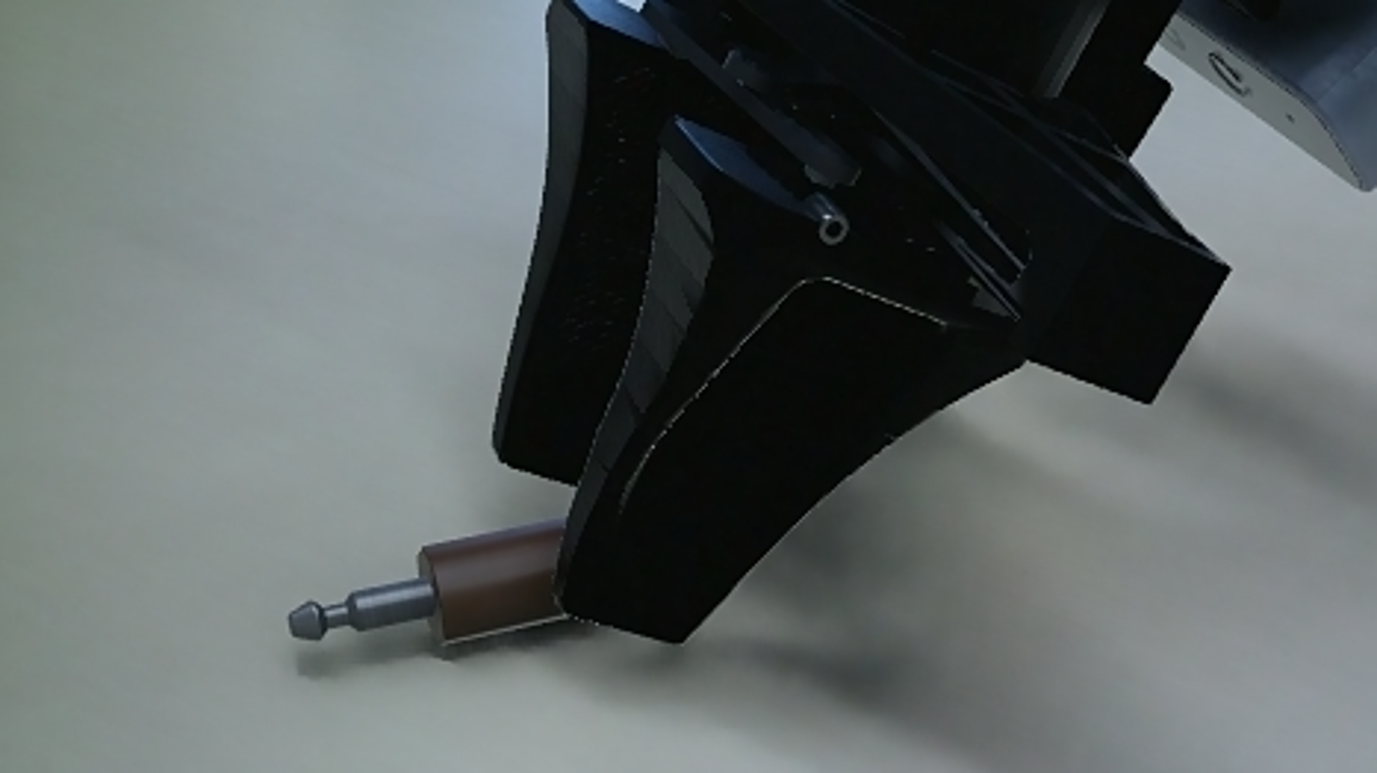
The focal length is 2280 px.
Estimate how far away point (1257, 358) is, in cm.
42.4
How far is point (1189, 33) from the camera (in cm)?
36.2
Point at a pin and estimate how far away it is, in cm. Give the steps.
Location: (496, 591)
Endpoints: (421, 546), (441, 645)
Span in pixels = sqrt((441 - 421)**2 + (645 - 546)**2) = 101 px
Real span ~ 1.5 cm
Depth = focal length * real span / span in pixels = 2280 * 1.5 / 101 = 33.9 cm
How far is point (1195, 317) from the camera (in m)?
0.265
